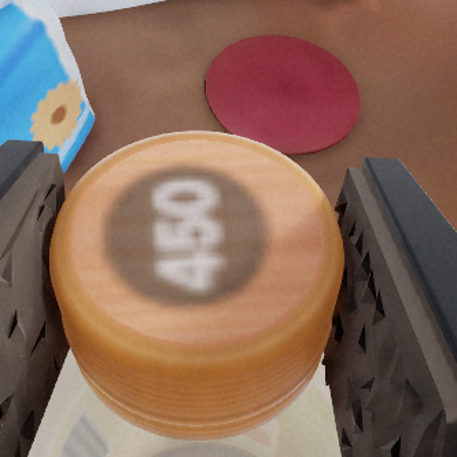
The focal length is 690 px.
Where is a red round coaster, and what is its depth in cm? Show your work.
Location: (313, 85)
Opposite edges: (211, 64), (356, 121)
Size in pixels = sqrt((356 - 211)^2 + (121 - 64)^2) = 156 px
Physical size ≈ 9.4 cm
Distance = focal length * physical size / size in pixels = 690 * 9.4 / 156 = 41.6 cm
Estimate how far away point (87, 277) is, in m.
0.068
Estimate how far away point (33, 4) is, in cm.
31.3
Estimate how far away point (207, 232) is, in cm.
7.1
